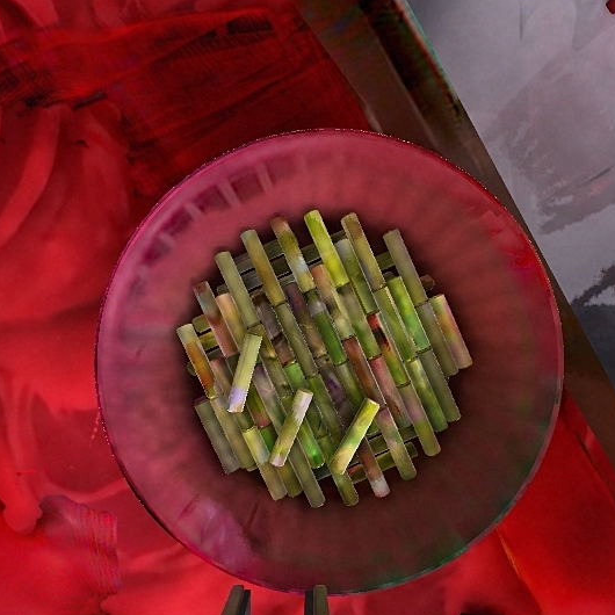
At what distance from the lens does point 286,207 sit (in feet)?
0.522

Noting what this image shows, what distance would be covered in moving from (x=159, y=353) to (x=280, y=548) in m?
0.101

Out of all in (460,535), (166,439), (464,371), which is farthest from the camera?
(464,371)

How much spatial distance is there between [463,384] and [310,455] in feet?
0.274

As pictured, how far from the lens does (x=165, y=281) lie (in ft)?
0.477

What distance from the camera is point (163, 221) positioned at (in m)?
0.130

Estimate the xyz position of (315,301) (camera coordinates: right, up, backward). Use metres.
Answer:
(0.004, 0.002, -0.155)

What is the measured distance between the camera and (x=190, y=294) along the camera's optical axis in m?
0.161

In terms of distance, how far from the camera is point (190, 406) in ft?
0.525

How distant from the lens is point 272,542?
0.424ft

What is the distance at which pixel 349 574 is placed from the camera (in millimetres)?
118

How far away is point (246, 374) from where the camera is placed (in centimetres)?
14.5

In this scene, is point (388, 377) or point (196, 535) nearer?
point (196, 535)

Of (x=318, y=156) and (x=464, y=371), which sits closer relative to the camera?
(x=318, y=156)

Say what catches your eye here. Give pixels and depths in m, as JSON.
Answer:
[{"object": "yellow-green cylinder", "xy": [237, 395], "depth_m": 0.143}]

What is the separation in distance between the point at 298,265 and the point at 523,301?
0.311 feet

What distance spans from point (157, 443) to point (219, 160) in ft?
0.379

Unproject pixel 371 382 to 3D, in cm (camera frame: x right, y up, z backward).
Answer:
(3.1, -3.6, -15.1)
